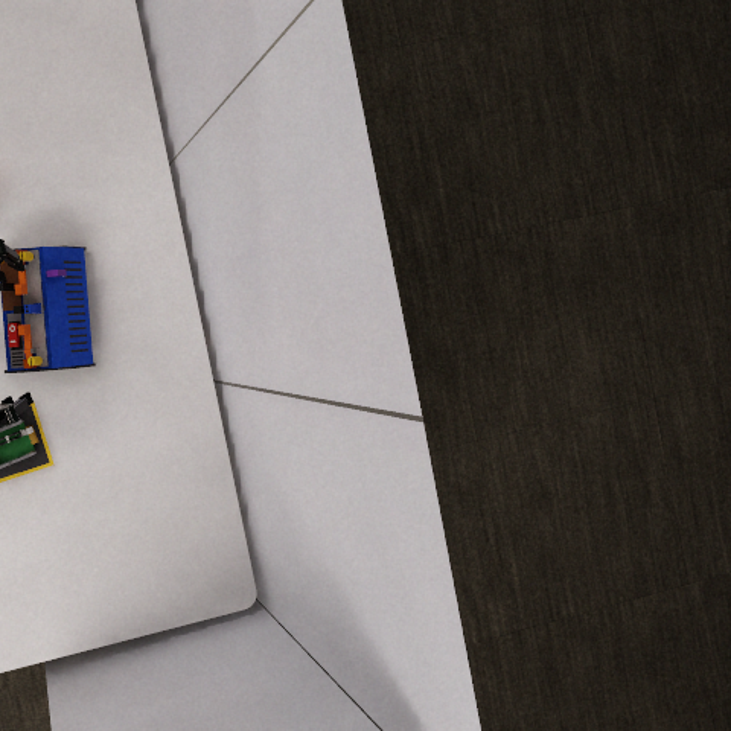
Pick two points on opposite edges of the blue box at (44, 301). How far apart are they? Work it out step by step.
True size ≈ 19.3 cm
Edges: (41, 247), (50, 369)
Size in the image = √((50 - 41)² + (369 - 247)²) = 122 px
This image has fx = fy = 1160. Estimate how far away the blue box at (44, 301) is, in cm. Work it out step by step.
Depth = focal length × true size / size in the image = 1160 × 19.3 / 122 = 183.5 cm
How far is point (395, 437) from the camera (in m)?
1.135
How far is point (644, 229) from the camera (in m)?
3.019
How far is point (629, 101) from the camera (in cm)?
300.4
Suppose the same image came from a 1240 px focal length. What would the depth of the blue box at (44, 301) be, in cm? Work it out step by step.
Depth = focal length × true size / size in the image = 1240 × 19.3 / 122 = 196.2 cm
